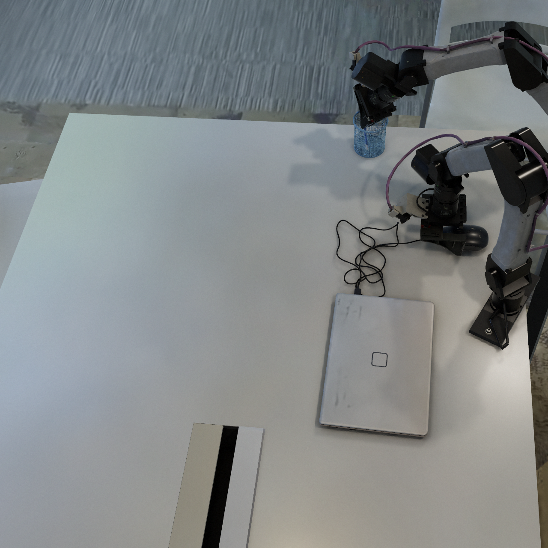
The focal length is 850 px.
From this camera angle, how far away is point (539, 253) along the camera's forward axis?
3.278m

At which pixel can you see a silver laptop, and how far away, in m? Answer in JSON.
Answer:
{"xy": [363, 335], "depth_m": 1.829}

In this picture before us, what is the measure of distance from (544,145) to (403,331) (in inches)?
44.22

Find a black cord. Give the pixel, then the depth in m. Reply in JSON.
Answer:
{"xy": [359, 279], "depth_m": 1.929}

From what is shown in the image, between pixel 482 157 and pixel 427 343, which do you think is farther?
pixel 427 343

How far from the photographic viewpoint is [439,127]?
269.4 centimetres

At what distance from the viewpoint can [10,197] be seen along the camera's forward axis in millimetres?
2612

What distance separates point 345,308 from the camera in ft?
6.143

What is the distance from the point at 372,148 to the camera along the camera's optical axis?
2.150 meters

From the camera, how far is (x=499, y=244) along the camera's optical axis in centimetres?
171.7

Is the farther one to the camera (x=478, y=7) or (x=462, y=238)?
(x=478, y=7)

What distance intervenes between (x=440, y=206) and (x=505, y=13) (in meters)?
1.264

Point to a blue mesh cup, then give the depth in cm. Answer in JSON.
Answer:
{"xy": [375, 143], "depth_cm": 213.6}

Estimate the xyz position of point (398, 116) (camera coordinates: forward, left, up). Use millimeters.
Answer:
(3778, -555, 704)

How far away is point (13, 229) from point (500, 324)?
1.477 m

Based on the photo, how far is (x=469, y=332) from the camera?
5.989 ft

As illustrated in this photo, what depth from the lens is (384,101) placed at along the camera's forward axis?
2.002 m

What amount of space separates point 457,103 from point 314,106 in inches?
46.78

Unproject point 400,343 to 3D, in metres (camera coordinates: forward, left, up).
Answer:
(1.811, -0.270, -0.149)

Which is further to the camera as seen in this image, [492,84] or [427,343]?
[492,84]
